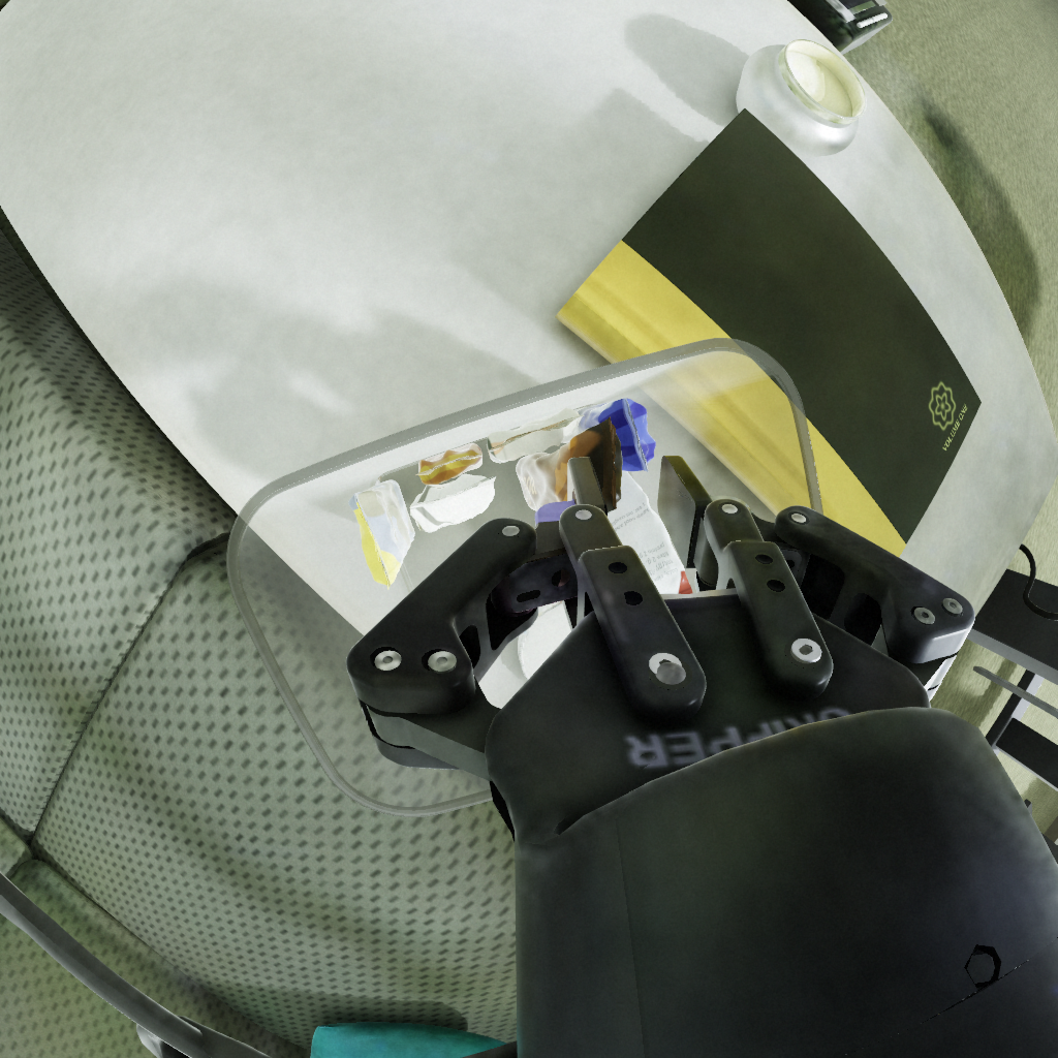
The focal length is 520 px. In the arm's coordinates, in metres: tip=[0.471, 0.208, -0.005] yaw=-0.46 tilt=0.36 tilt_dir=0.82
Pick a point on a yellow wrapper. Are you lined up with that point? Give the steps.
Yellow wrapper: pixel (380, 532)
Going straight down, the gripper lands at: (617, 477)
Offset right in the image ≈ -0.085 m
Offset up in the image ≈ -0.017 m
Image right, in the arm's axes = (cos(yaw), sin(yaw)) = (cos(-0.46), sin(-0.46)) = (0.896, -0.444)
Image up, in the arm's axes = (-sin(yaw), cos(yaw)) = (0.444, 0.896)
Move = offset right * image right + offset up * image up = -0.085 * (0.896, -0.444) + (-0.017) * (0.444, 0.896) = (-0.084, 0.023) m
Target = tip + move = (0.471, 0.208) + (-0.084, 0.023) = (0.387, 0.231) m
Distance to move = sqrt((-0.084)^2 + 0.023^2) = 0.087 m
Lined up (within 0.02 m)? 0.087 >= 0.02, so no
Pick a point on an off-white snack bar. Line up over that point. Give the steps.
Off-white snack bar: pixel (530, 435)
Going straight down, the gripper lands at: (617, 477)
Offset right in the image ≈ -0.026 m
Offset up in the image ≈ 0.015 m
Image right, in the arm's axes = (cos(yaw), sin(yaw)) = (cos(-0.46), sin(-0.46)) = (0.896, -0.444)
Image up, in the arm's axes = (-sin(yaw), cos(yaw)) = (0.444, 0.896)
Move = offset right * image right + offset up * image up = -0.026 * (0.896, -0.444) + 0.015 * (0.444, 0.896) = (-0.017, 0.025) m
Target = tip + move = (0.471, 0.208) + (-0.017, 0.025) = (0.454, 0.233) m
Distance to move = sqrt((-0.017)^2 + 0.025^2) = 0.030 m
Already lined up (within 0.02 m)? 0.030 >= 0.02, so no
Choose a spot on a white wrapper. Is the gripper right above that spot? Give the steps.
White wrapper: pixel (479, 494)
Going straight down, the gripper lands at: (617, 477)
Offset right in the image ≈ -0.048 m
Offset up in the image ≈ -0.005 m
Image right, in the arm's axes = (cos(yaw), sin(yaw)) = (cos(-0.46), sin(-0.46)) = (0.896, -0.444)
Image up, in the arm's axes = (-sin(yaw), cos(yaw)) = (0.444, 0.896)
Move = offset right * image right + offset up * image up = -0.048 * (0.896, -0.444) + (-0.005) * (0.444, 0.896) = (-0.045, 0.017) m
Target = tip + move = (0.471, 0.208) + (-0.045, 0.017) = (0.426, 0.225) m
Distance to move = sqrt((-0.045)^2 + 0.017^2) = 0.048 m
Lined up (within 0.02 m)? 0.048 >= 0.02, so no
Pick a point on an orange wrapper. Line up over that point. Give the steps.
Orange wrapper: pixel (452, 466)
Going straight down, the gripper lands at: (617, 477)
Offset right in the image ≈ -0.059 m
Offset up in the image ≈ 0.002 m
Image right, in the arm's axes = (cos(yaw), sin(yaw)) = (cos(-0.46), sin(-0.46)) = (0.896, -0.444)
Image up, in the arm's axes = (-sin(yaw), cos(yaw)) = (0.444, 0.896)
Move = offset right * image right + offset up * image up = -0.059 * (0.896, -0.444) + 0.002 * (0.444, 0.896) = (-0.052, 0.028) m
Target = tip + move = (0.471, 0.208) + (-0.052, 0.028) = (0.419, 0.236) m
Distance to move = sqrt((-0.052)^2 + 0.028^2) = 0.059 m
Already lined up (within 0.02 m)? 0.059 >= 0.02, so no
